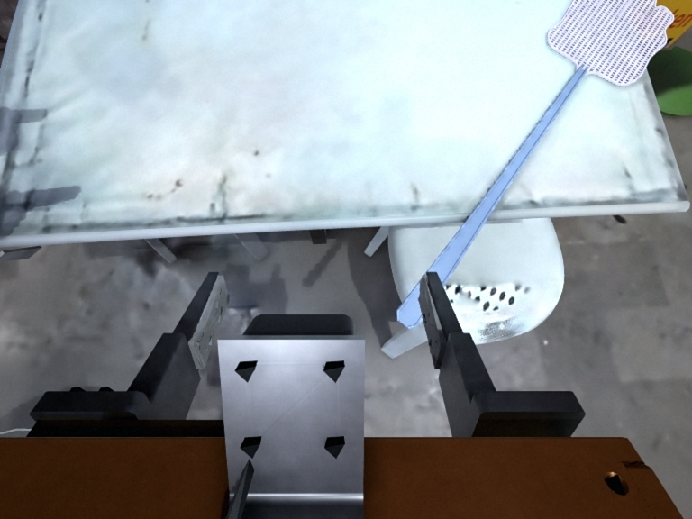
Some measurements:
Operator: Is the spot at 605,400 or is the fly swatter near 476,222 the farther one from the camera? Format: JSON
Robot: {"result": "spot at 605,400"}
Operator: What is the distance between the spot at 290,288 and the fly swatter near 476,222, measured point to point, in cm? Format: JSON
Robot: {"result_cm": 77.1}
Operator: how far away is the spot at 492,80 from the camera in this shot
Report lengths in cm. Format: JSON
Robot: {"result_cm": 39.4}
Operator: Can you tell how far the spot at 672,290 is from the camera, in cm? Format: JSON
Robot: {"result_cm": 105.5}
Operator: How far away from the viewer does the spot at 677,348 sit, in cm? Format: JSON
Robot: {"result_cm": 101.3}
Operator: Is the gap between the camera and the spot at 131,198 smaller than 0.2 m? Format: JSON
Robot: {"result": false}
